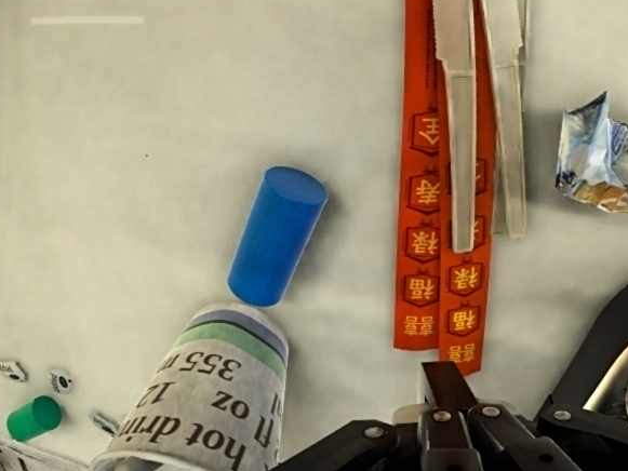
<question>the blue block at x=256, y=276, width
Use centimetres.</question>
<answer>2.9 centimetres or so.</answer>
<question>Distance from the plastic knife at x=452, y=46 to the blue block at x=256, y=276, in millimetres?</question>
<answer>About 129 millimetres, straight-line.</answer>
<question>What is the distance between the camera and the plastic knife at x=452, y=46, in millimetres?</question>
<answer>Roughly 174 millimetres.</answer>
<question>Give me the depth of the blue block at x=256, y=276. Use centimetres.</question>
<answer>Around 21.6 centimetres.</answer>
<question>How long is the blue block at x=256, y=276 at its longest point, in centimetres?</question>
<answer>Looks like 6.6 centimetres.</answer>
